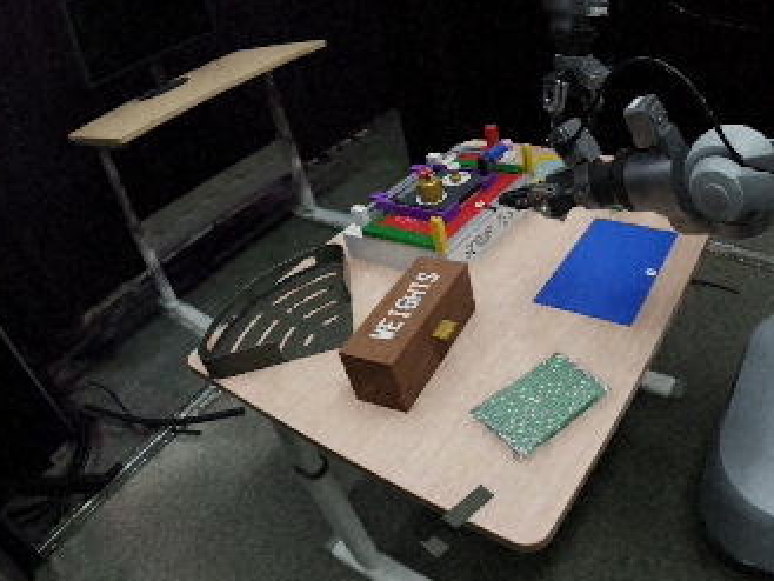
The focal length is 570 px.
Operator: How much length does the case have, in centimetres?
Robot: 21.0
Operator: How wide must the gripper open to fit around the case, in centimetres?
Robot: 10.5
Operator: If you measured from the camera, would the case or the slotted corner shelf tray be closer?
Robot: case
